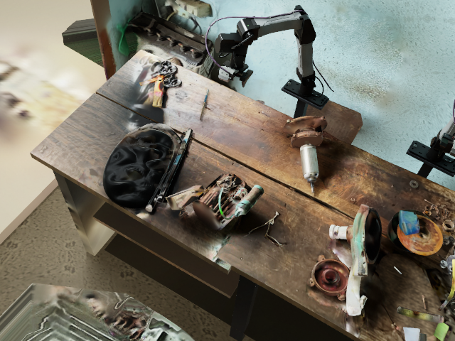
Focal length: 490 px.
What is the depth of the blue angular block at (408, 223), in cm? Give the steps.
Actual size ≈ 8.7 cm
Edges: (406, 211), (410, 234)
Size in pixels = √((410 − 406)² + (234 − 211)²) = 23 px
Distance = focal length × actual size / size in pixels = 490 × 8.7 / 23 = 185.3 cm
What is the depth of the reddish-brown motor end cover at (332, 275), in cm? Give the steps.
Actual size ≈ 13.5 cm
Edges: (324, 294), (339, 260)
Size in pixels = √((339 − 324)² + (294 − 260)²) = 37 px
Distance = focal length × actual size / size in pixels = 490 × 13.5 / 37 = 178.8 cm
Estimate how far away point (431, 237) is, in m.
1.757
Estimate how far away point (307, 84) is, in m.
2.118
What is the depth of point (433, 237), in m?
1.758
